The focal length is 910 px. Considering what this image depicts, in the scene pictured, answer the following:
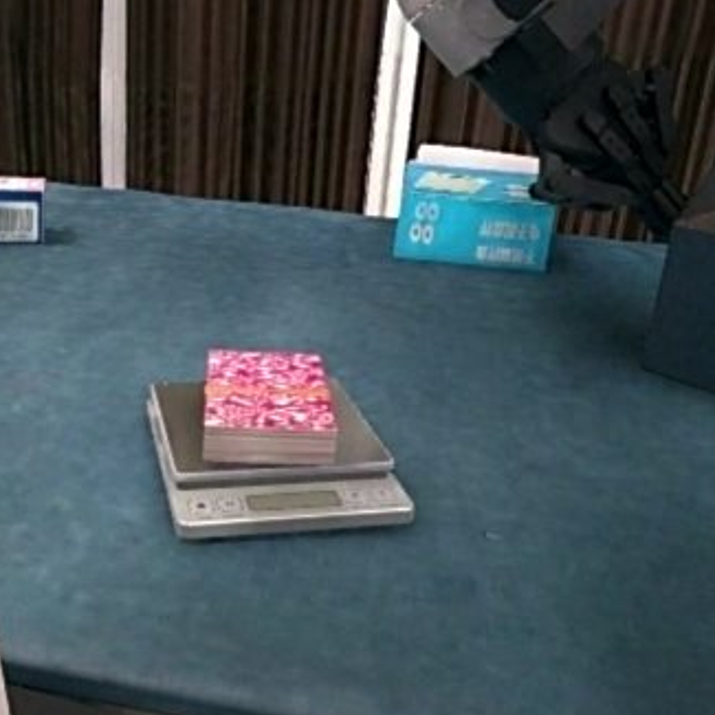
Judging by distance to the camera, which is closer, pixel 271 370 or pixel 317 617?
pixel 317 617

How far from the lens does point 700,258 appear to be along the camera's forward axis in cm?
57.3

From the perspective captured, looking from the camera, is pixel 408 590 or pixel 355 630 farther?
pixel 408 590

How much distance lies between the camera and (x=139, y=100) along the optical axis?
57.53 inches

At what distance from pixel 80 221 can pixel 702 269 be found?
54.3cm

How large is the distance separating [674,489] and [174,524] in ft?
0.812

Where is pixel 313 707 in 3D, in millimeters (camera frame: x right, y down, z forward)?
(-15, 115, 303)

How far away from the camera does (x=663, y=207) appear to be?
0.611m

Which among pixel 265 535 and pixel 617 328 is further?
pixel 617 328

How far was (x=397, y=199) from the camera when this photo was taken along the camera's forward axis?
1.280 meters

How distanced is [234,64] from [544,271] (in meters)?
0.745

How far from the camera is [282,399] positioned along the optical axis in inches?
16.82

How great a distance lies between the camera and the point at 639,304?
29.49 inches

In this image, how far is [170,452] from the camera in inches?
16.04

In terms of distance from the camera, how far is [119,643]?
1.037 feet

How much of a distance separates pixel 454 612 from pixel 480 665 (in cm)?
2.9

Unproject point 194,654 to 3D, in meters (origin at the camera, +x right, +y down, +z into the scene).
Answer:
(-0.058, 0.104, 0.316)
